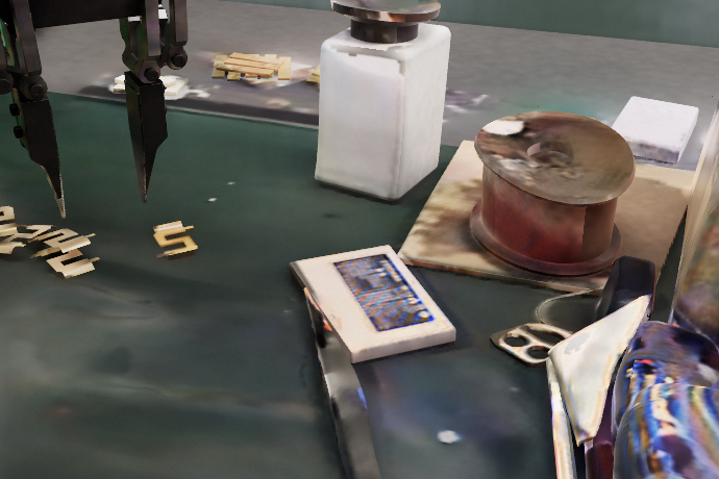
Query: Would the white bottle located at <379, 136> go between two walls 3 cm apart?
Result: No.
Query: How far from the reddish-brown round container located at <536, 181> is the white bottle located at <379, 136> in cm? No need to be exact. Tell me briefly.
Result: Roughly 10 cm.
Query: distance from camera to the white framed small display located at <355, 311> in cm? No need to be exact. Tell me briefly.
Result: The white framed small display located at <355, 311> sits about 41 cm away.
Query: How wide is the reddish-brown round container located at <536, 181>, so I know how far to open the claw in cm? No need to be exact. Tell me briefly.
Result: Around 6 cm, I'd say.
Query: depth check: the steel tweezers located at <339, 402> vs the gold connector located at <164, 228>, which is farther
Tell me briefly.
Result: The gold connector is further.
Query: Give me the depth of the reddish-brown round container located at <536, 181>. (in cm) No need to be exact. Tell me briefly.
Result: Looks like 43 cm.
